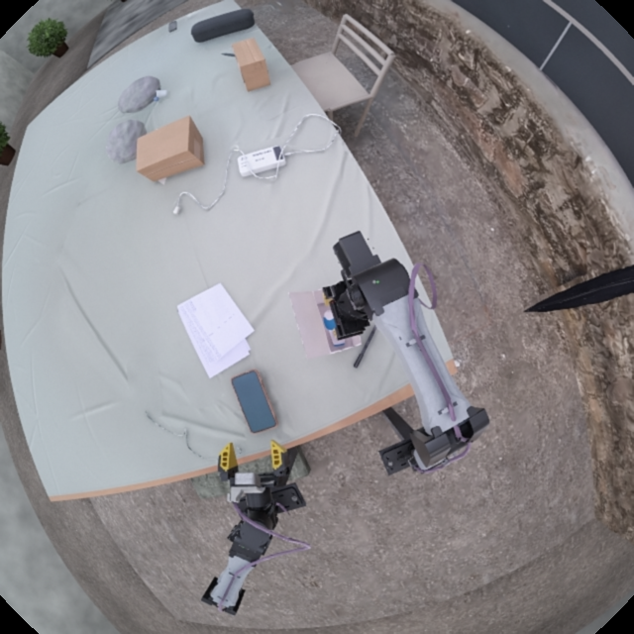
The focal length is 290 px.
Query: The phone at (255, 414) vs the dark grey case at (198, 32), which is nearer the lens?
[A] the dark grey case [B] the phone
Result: [B]
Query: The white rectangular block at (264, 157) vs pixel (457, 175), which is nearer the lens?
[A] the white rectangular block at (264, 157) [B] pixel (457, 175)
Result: [A]
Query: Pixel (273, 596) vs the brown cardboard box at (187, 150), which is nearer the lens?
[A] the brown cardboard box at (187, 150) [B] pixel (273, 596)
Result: [A]
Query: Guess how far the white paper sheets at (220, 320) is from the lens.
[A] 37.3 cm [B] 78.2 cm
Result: [B]
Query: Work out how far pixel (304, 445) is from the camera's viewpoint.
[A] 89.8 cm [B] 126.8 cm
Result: [B]
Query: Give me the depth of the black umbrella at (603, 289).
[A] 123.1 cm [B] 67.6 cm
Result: [B]
